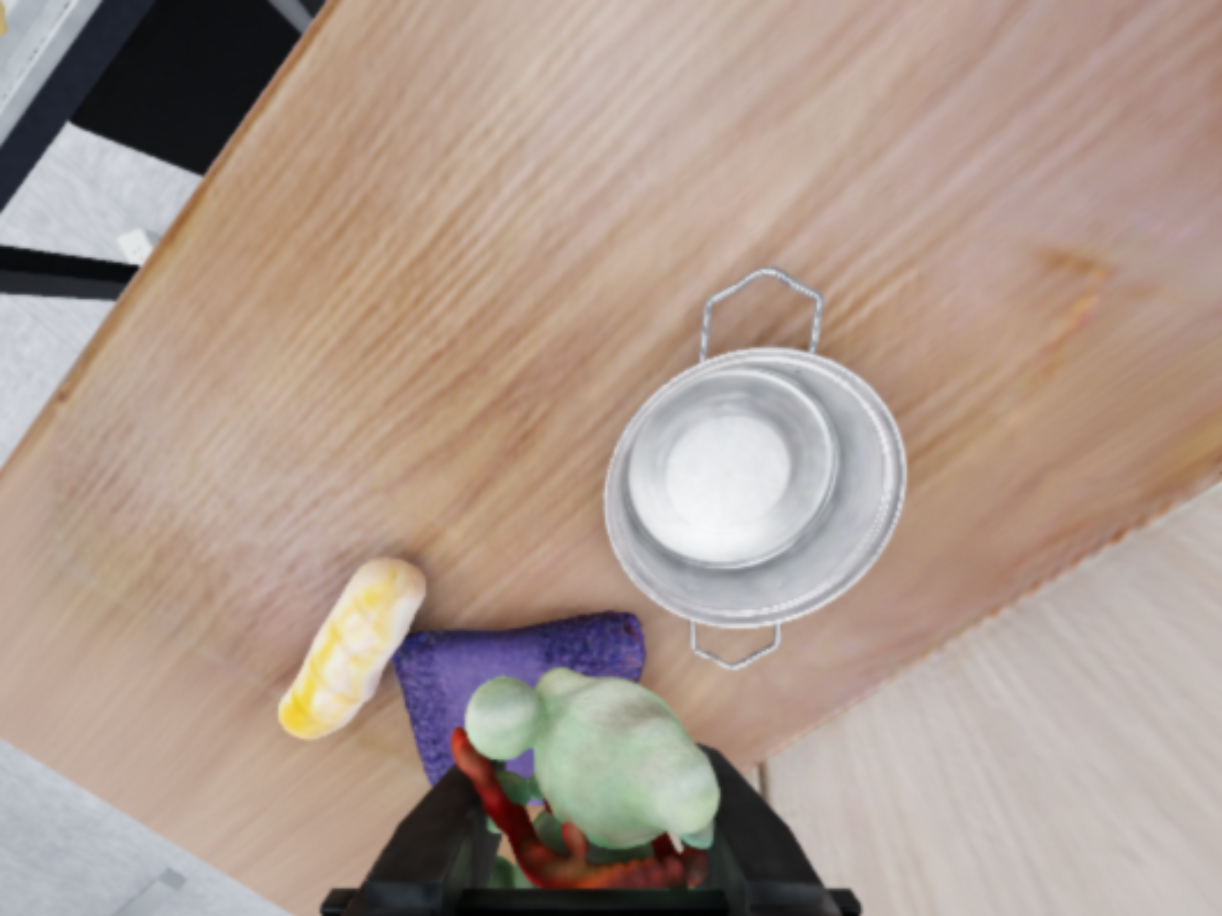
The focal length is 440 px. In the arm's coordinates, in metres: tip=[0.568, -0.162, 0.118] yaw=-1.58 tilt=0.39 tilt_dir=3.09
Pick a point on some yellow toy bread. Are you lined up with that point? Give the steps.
Yellow toy bread: pixel (376, 608)
Going straight down, the gripper lands at: (594, 620)
Gap right in the image: about -0.084 m
Gap up in the image: about 0.017 m
Image right, in the arm's axes = (cos(yaw), sin(yaw)) = (cos(-1.58), sin(-1.58)) = (-0.009, -1.000)
Image up, in the arm's axes = (-sin(yaw), cos(yaw)) = (1.000, -0.009)
Move = gap right * image right + gap up * image up = -0.084 * (-0.009, -1.000) + 0.017 * (1.000, -0.009) = (0.018, 0.084) m
New position = tip + move = (0.568, -0.162) + (0.018, 0.084) = (0.586, -0.078) m
Length of the move = sqrt(0.018^2 + 0.084^2) = 0.086 m
Lined up (within 0.02 m)? 0.086 >= 0.02, so no
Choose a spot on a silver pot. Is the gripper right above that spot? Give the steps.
Silver pot: pixel (716, 516)
Going straight down, the gripper lands at: (594, 620)
Gap right in the image: about 0.051 m
Gap up in the image: about 0.046 m
Image right, in the arm's axes = (cos(yaw), sin(yaw)) = (cos(-1.58), sin(-1.58)) = (-0.009, -1.000)
Image up, in the arm's axes = (-sin(yaw), cos(yaw)) = (1.000, -0.009)
Move = gap right * image right + gap up * image up = 0.051 * (-0.009, -1.000) + 0.046 * (1.000, -0.009) = (0.046, -0.051) m
New position = tip + move = (0.568, -0.162) + (0.046, -0.051) = (0.614, -0.213) m
Length of the move = sqrt(0.046^2 + (-0.051)^2) = 0.069 m
Lined up (within 0.02 m)? 0.069 >= 0.02, so no
